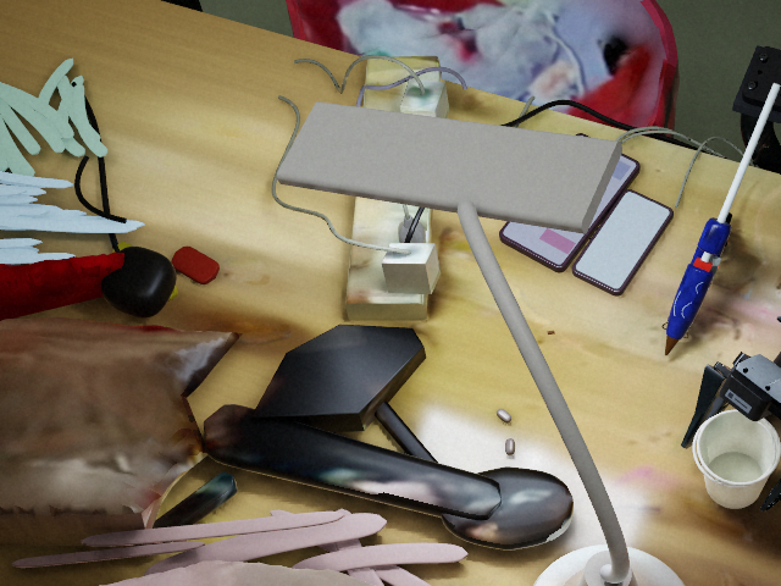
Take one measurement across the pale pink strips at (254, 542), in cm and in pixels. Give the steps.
Actual size ~ 34.2 cm
Edges: (89, 536), (467, 552)
Size in pixels = sqrt((467 - 89)**2 + (552 - 536)**2) = 378 px
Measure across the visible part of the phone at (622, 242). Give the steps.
Actual size ~ 5.9 cm
Edges: (599, 226), (646, 258)
Size in pixels = sqrt((646 - 599)**2 + (258 - 226)**2) = 57 px
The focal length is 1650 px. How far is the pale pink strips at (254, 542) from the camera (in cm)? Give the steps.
Depth = focal length * actual size / size in pixels = 1650 * 34.2 / 378 = 149.3 cm
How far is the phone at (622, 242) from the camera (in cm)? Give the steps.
Depth = focal length * actual size / size in pixels = 1650 * 5.9 / 57 = 170.8 cm
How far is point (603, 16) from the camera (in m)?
2.129
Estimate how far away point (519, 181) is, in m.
1.222
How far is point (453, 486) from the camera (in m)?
1.502
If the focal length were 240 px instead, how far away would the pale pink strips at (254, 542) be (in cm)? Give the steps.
Depth = focal length * actual size / size in pixels = 240 * 34.2 / 378 = 21.7 cm
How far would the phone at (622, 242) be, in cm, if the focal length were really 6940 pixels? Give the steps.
Depth = focal length * actual size / size in pixels = 6940 * 5.9 / 57 = 718.4 cm
